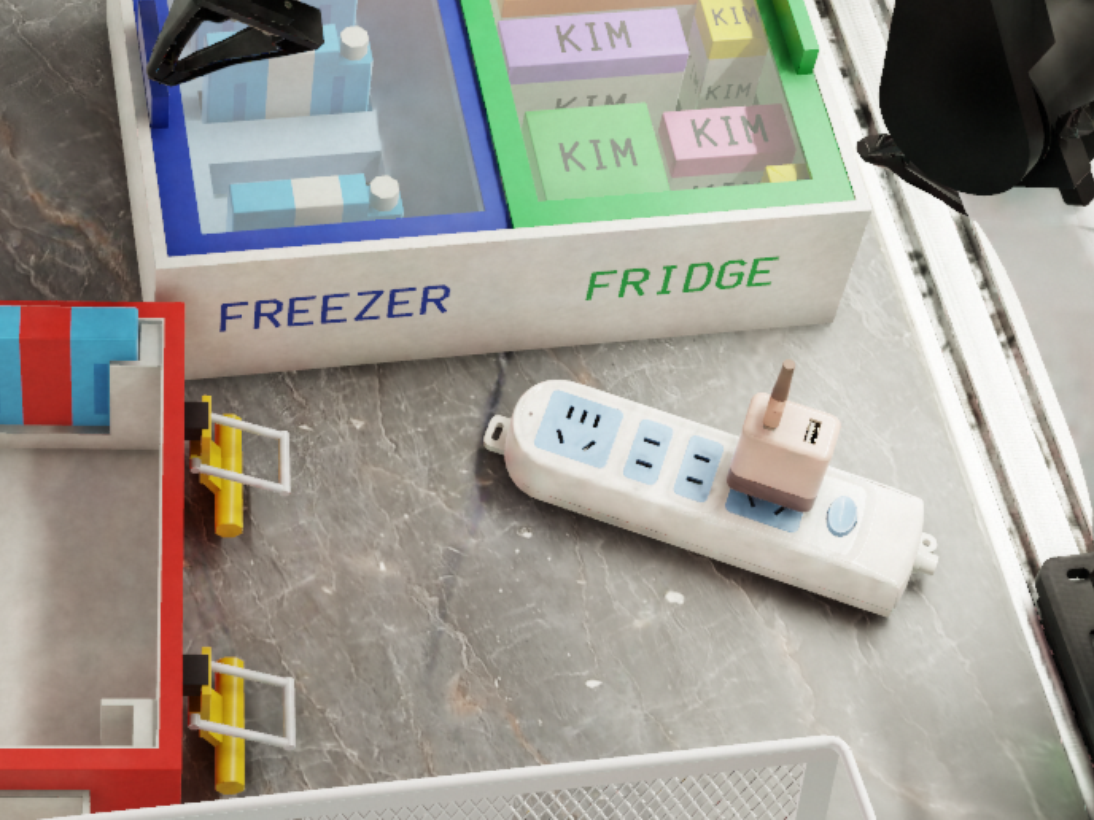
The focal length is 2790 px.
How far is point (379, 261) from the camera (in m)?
1.252
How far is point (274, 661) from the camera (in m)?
1.217
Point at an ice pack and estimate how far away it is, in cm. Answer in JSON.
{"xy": [35, 363], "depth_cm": 121.8}
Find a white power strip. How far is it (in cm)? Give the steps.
Pixel: (597, 472)
Endpoints: (491, 419), (936, 567)
Size in pixels = √((936 - 491)² + (567 - 419)²) = 469 px
Actual size ≈ 21.2 cm
Distance = focal length × actual size / size in pixels = 2790 × 21.2 / 469 = 126.1 cm
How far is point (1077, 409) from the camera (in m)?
1.081
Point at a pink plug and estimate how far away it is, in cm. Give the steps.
Pixel: (779, 472)
Endpoints: (746, 419), (834, 448)
Size in pixels = √((834 - 746)² + (448 - 419)²) = 93 px
Actual size ≈ 4.0 cm
Distance = focal length × actual size / size in pixels = 2790 × 4.0 / 93 = 120.0 cm
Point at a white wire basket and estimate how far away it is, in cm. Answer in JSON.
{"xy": [501, 790], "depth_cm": 75.8}
